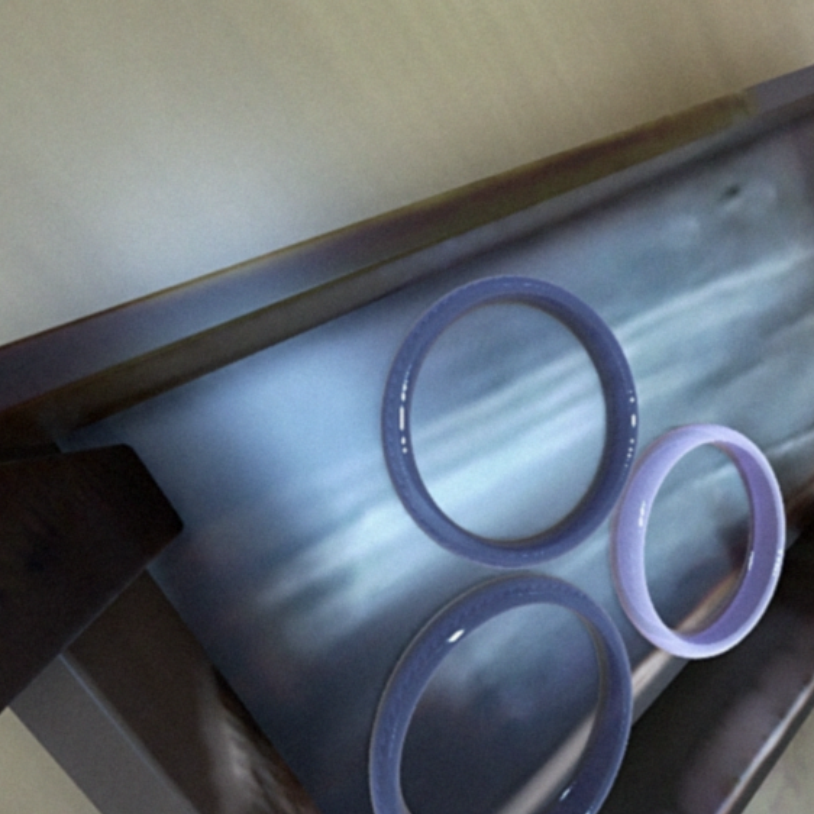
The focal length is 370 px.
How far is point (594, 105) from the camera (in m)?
0.11
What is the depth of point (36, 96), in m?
0.07
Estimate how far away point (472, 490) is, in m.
0.09
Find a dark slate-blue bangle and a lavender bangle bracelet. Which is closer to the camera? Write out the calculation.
Dark slate-blue bangle: at (471, 293), depth ≈ 7.9 cm
Lavender bangle bracelet: at (697, 643), depth ≈ 10.6 cm
Comparison: 7.9 < 10.6
Closer: dark slate-blue bangle
